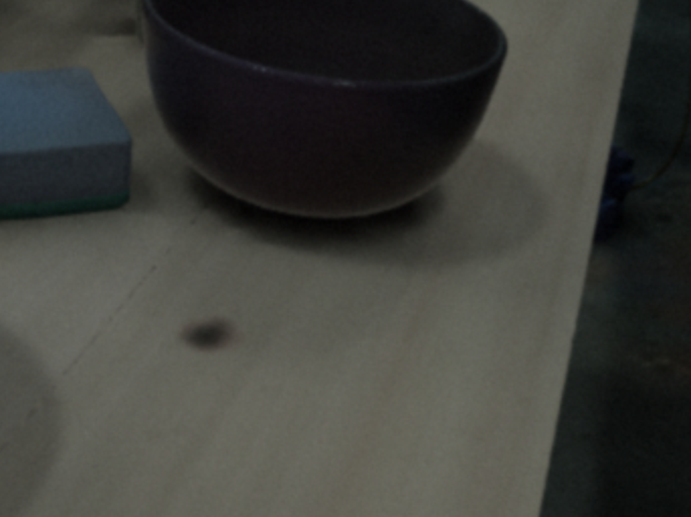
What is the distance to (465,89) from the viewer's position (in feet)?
1.476

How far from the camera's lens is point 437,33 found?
0.534 m

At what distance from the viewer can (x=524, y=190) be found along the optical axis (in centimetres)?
54.6

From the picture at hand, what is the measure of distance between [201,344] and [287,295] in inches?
1.75

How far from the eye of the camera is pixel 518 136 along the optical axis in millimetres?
597

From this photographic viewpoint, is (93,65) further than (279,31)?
Yes

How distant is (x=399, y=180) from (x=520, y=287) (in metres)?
0.062

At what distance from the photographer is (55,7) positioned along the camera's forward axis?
65.9 cm

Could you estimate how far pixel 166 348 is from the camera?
1.346 feet

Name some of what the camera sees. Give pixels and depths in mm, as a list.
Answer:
- dark purple round bowl (328, 91): 427 mm

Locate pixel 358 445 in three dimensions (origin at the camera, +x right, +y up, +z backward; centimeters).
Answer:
(0.4, -5.6, -38.0)

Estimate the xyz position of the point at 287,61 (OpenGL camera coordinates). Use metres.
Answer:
(-0.025, 0.086, -0.555)

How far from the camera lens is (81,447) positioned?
1.192ft

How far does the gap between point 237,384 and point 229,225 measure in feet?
0.335

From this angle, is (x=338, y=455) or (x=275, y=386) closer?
(x=338, y=455)

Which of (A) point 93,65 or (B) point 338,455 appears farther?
(A) point 93,65

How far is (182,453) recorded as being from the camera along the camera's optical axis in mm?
366

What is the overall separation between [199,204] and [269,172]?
2.13 inches
